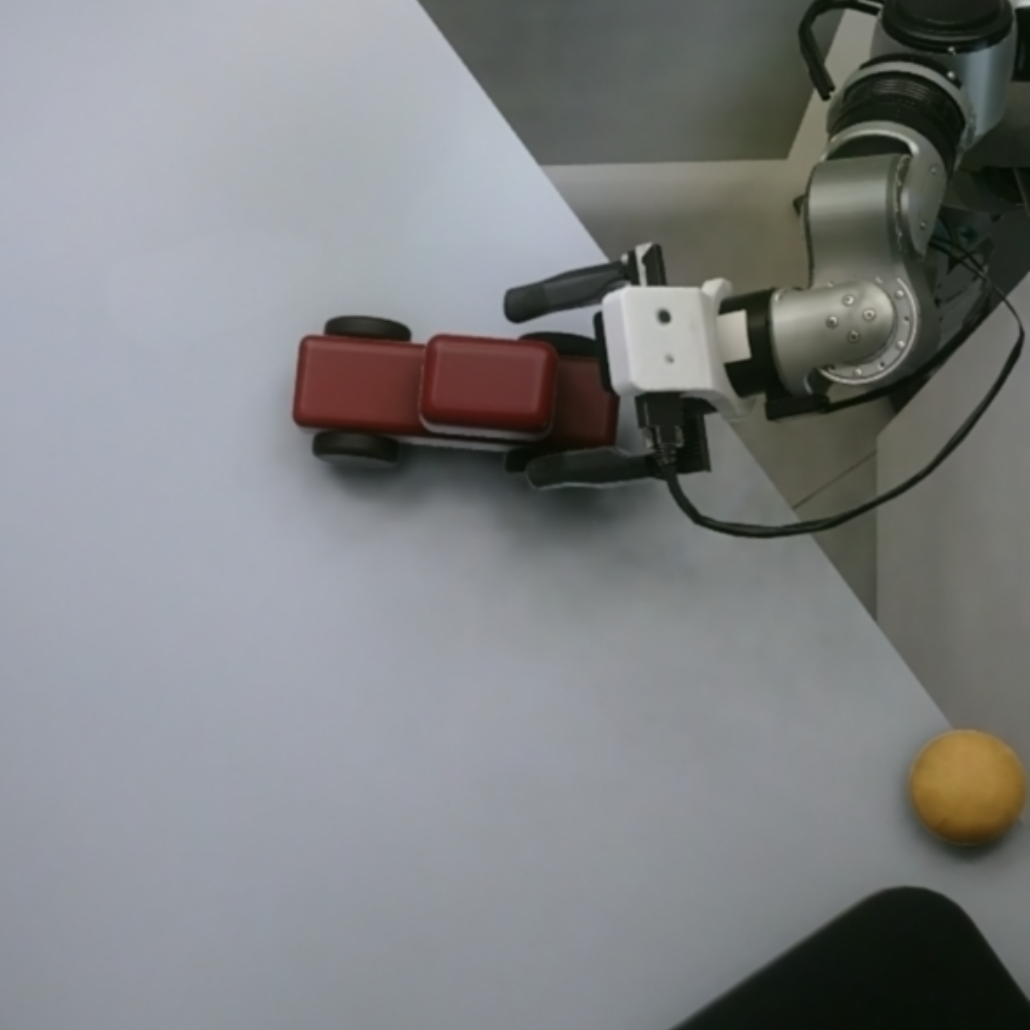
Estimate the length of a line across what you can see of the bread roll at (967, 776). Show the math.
Real size ≈ 5.7 cm
Edge pixels: (967, 730), (967, 845)
Apparent size = 845 - 730 = 115 px
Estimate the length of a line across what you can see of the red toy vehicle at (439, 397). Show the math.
Real size ≈ 16.3 cm
Edge pixels: (294, 385), (618, 412)
Apparent size = √((618 - 294)² + (412 - 385)²) = 325 px
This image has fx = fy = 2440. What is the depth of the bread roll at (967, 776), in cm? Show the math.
Depth = focal length · real size / apparent size = 2440 · 5.7 / 115 = 120.9 cm
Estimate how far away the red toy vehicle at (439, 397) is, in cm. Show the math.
Depth = focal length · real size / apparent size = 2440 · 16.3 / 325 = 122.4 cm
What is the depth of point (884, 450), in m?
2.194
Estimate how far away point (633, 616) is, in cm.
126.2
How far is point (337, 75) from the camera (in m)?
1.305
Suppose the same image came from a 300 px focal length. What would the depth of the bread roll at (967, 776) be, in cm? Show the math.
Depth = focal length · real size / apparent size = 300 · 5.7 / 115 = 14.9 cm
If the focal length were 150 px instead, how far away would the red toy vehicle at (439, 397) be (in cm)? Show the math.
Depth = focal length · real size / apparent size = 150 · 16.3 / 325 = 7.5 cm
